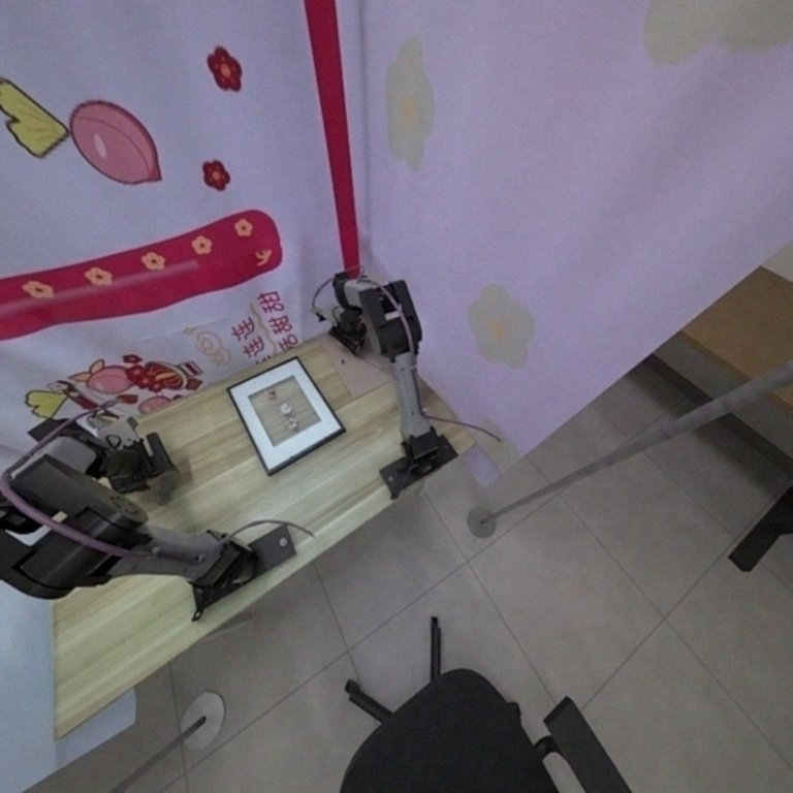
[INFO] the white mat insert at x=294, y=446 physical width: 8.2 inches
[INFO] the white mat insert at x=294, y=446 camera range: 30.0 inches
